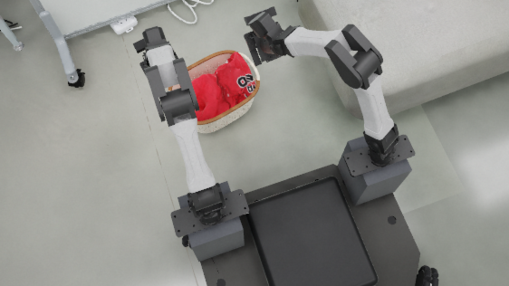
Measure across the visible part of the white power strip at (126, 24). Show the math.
True span ~ 9.0 cm
Endpoints: (114, 29), (136, 21)
Apparent span = sqrt((136 - 114)**2 + (29 - 21)**2) = 23 px
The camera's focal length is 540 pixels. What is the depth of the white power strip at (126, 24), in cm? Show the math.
Depth = focal length * true span / apparent span = 540 * 9.0 / 23 = 211.3 cm
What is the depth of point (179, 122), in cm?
122.5
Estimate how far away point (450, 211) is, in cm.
187.6
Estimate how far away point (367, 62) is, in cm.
125.1
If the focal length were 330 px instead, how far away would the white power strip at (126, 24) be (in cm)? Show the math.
Depth = focal length * true span / apparent span = 330 * 9.0 / 23 = 129.1 cm
